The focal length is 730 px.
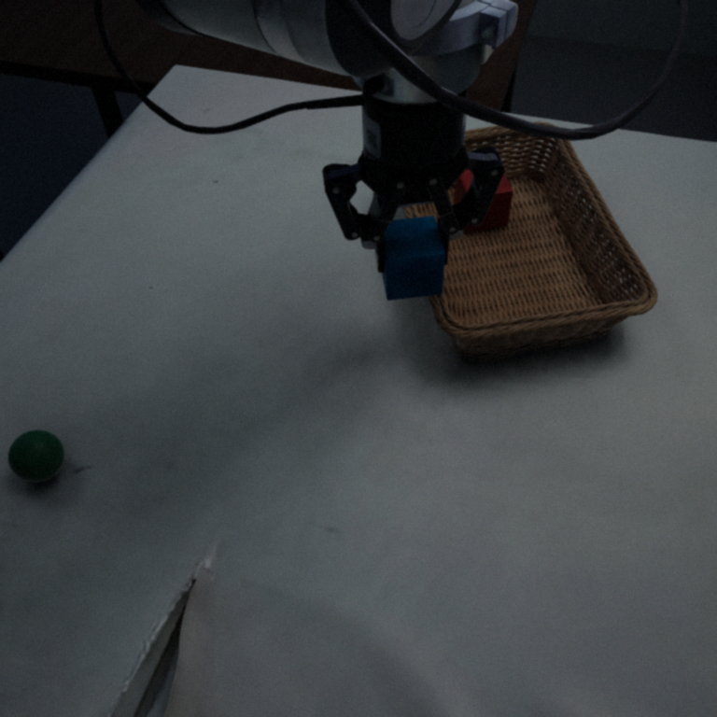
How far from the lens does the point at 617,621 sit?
21.27 inches

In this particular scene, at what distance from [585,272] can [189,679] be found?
1.757ft

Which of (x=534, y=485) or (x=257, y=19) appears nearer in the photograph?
(x=257, y=19)

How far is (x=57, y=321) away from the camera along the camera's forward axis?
75.1 centimetres

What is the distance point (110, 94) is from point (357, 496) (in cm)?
175.1

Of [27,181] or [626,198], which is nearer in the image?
[626,198]

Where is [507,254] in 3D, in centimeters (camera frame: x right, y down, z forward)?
(16.0, -11.2, 78.1)

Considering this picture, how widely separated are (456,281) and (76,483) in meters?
0.414

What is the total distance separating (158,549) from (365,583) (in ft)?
0.558

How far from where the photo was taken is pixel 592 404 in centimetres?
66.4

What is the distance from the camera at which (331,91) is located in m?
1.008

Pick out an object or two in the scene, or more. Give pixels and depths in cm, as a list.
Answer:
- blue cube (425, 263): 61.2 cm
- green ball (38, 461): 60.3 cm

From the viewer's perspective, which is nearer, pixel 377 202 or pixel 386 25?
pixel 386 25

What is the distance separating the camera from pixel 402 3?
354 millimetres

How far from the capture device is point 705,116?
223.1 cm

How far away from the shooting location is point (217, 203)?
33.98 inches

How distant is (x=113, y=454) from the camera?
2.124ft

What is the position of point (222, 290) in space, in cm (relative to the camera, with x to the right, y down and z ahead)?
(-14.4, -7.2, 77.2)
